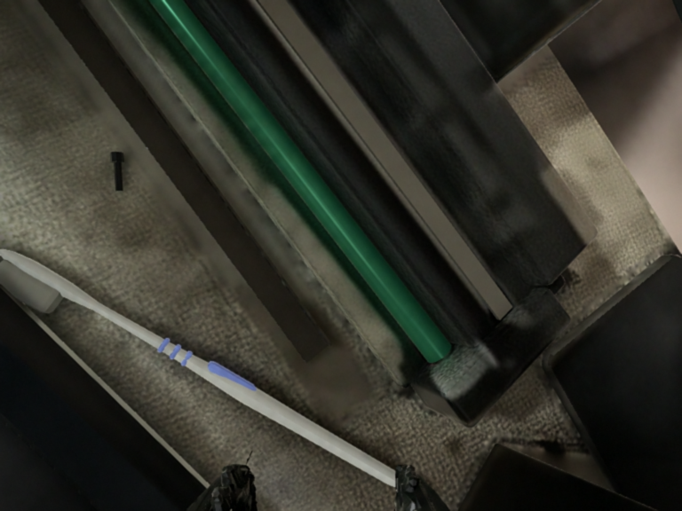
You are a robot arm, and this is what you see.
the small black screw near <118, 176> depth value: 18.6 centimeters
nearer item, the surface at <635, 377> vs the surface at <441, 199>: The surface at <441, 199>
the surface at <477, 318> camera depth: 19.5 centimeters
